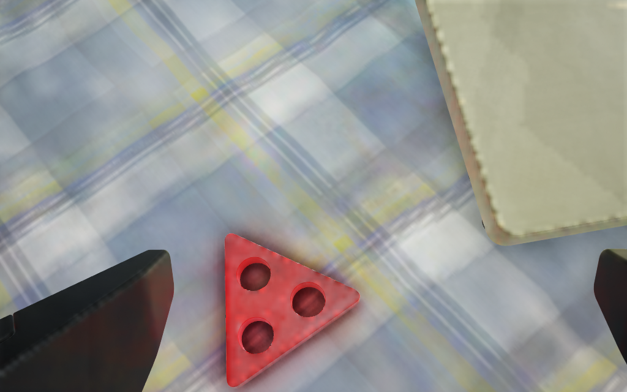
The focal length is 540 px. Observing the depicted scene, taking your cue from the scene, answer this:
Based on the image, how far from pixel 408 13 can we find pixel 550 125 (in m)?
0.104

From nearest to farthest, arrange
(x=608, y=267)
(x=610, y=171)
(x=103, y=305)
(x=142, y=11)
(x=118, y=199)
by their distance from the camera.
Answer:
(x=103, y=305), (x=608, y=267), (x=610, y=171), (x=118, y=199), (x=142, y=11)

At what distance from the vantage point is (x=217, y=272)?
20.0 cm

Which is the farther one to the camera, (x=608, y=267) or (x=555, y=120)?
(x=555, y=120)

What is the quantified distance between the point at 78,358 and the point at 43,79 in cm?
19.5

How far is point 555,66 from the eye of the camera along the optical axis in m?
0.173

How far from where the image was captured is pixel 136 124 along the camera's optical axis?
22.6 centimetres

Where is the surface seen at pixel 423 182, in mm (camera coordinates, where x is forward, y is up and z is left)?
(211, 5, -43)

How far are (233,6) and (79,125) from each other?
0.087m

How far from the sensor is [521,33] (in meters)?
0.178

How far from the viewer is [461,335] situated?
0.189 m

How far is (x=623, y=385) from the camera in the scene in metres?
0.181

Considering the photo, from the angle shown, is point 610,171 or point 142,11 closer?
point 610,171

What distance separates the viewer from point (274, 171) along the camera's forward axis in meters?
0.214

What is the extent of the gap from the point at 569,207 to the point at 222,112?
13.8 centimetres

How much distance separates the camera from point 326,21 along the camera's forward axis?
0.795 feet

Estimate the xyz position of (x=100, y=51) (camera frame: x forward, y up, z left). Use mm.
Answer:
(241, 65, 96)
